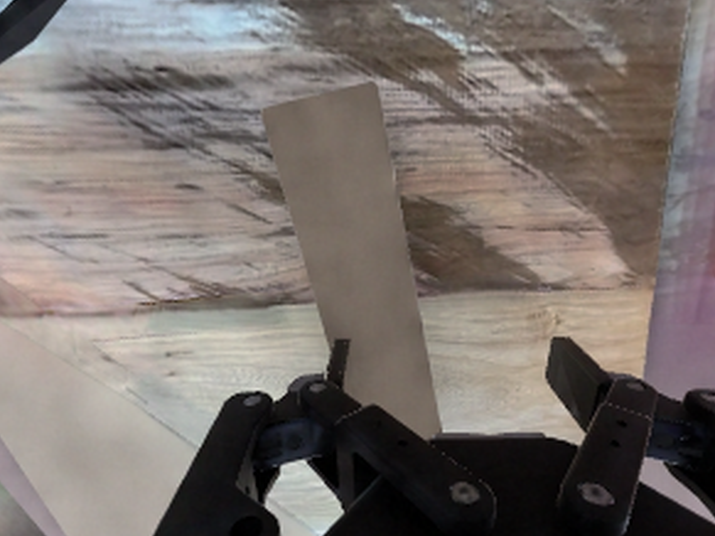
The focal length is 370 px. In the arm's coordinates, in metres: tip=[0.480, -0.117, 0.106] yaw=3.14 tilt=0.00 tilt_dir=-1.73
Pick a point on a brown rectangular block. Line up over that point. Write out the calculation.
Brown rectangular block: pixel (337, 151)
Spot straight below the gripper: (426, 290)
Gap right in the image ≈ -0.048 m
Gap up in the image ≈ 0.082 m
Image right, in the arm's axes = (cos(yaw), sin(yaw)) = (cos(3.14), sin(3.14)) = (-1.000, 0.002)
Image up, in the arm's axes = (-sin(yaw), cos(yaw)) = (-0.002, -1.000)
Move = gap right × image right + gap up × image up = -0.048 × (-1.000, 0.002) + 0.082 × (-0.002, -1.000) = (0.048, -0.082) m
Goal = tip + move = (0.480, -0.117) + (0.048, -0.082) = (0.528, -0.199) m
Distance to move = √(0.048² + (-0.082)²) = 0.095 m
Lined up before moving (within 0.02 m)? 0.095 ≥ 0.02, so no
